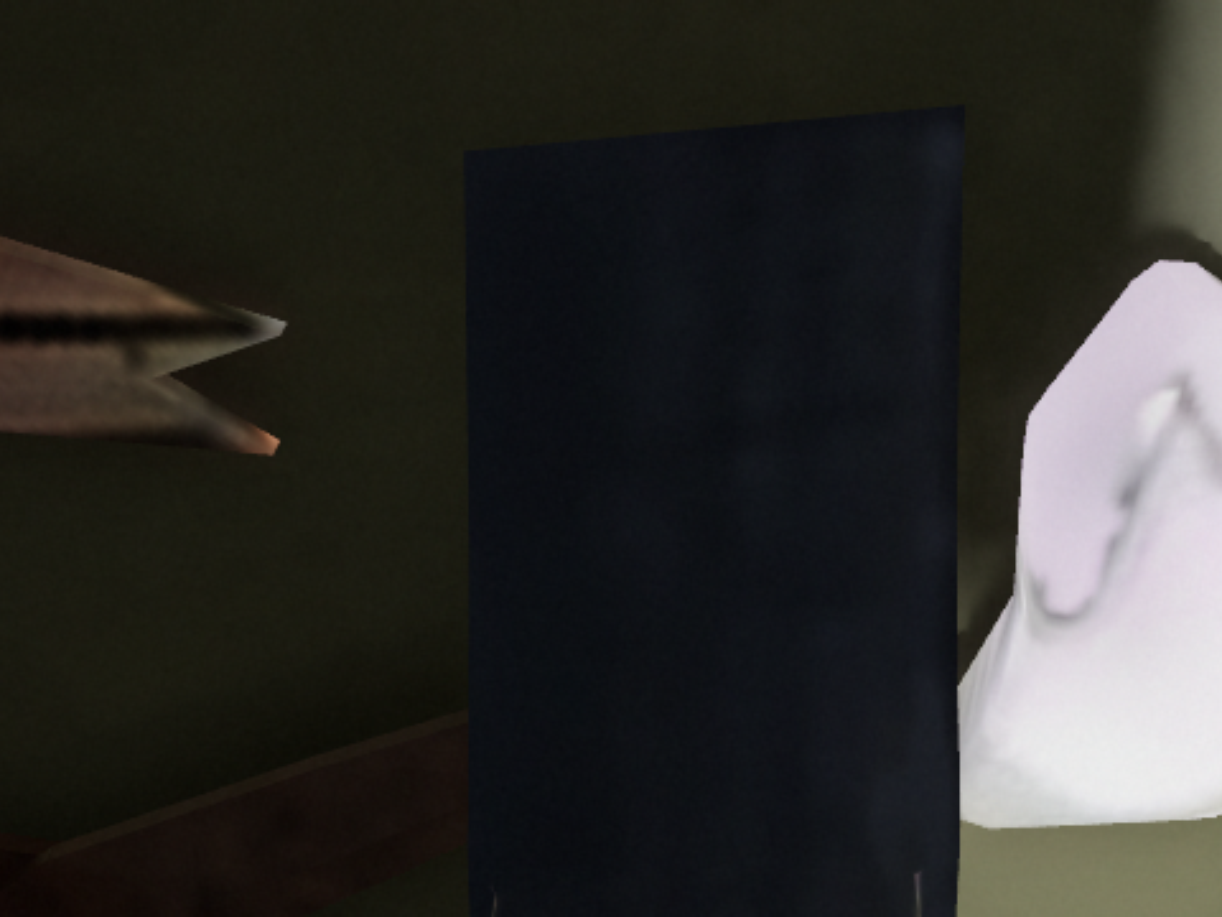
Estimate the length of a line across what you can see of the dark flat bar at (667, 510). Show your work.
Real size ~ 2.6 cm
Edges: (468, 510), (956, 510)
Size in pixels = 956 - 468 = 488 px
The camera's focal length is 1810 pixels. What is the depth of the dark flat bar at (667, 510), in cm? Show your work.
Depth = focal length * real size / size in pixels = 1810 * 2.6 / 488 = 9.6 cm
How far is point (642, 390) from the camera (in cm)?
9.6
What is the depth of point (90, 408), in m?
0.159
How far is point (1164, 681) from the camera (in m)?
0.162
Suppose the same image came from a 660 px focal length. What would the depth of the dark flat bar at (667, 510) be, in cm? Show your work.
Depth = focal length * real size / size in pixels = 660 * 2.6 / 488 = 3.5 cm
